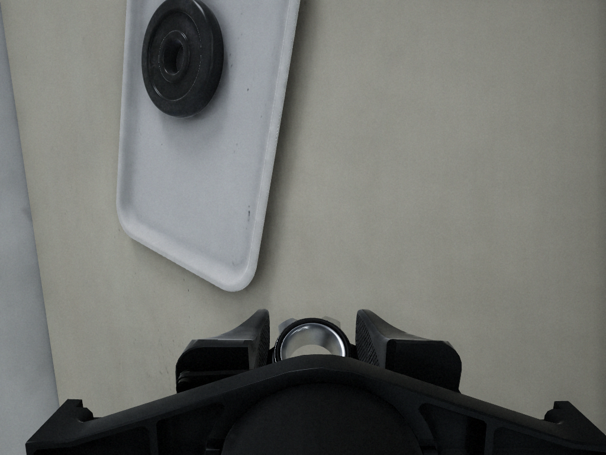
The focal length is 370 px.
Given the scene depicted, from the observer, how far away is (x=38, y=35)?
47.5cm

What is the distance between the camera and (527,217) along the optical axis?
0.188 meters

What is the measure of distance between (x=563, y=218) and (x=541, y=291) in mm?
38

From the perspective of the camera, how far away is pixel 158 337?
39.3cm

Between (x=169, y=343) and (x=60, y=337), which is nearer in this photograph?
(x=169, y=343)

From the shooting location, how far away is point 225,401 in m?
0.101

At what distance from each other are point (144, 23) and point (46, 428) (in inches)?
13.52

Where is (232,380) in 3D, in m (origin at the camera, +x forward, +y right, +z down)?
(0.105, -0.020, 0.043)

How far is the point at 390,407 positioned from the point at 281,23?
9.67 inches

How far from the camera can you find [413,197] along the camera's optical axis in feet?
0.723

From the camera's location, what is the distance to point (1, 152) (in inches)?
20.73

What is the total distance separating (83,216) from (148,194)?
15.1 cm

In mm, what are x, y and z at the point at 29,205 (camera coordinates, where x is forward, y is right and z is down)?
(551, -404, -33)

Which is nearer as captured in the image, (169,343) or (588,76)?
(588,76)

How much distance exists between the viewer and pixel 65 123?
0.459 metres

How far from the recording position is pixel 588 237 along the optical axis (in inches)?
6.88

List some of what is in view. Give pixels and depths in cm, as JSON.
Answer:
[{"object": "silver star nut", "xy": [300, 336], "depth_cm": 19.3}, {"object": "black plate", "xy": [208, 45], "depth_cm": 27.6}]

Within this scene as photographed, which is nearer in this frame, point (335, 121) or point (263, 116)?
point (335, 121)
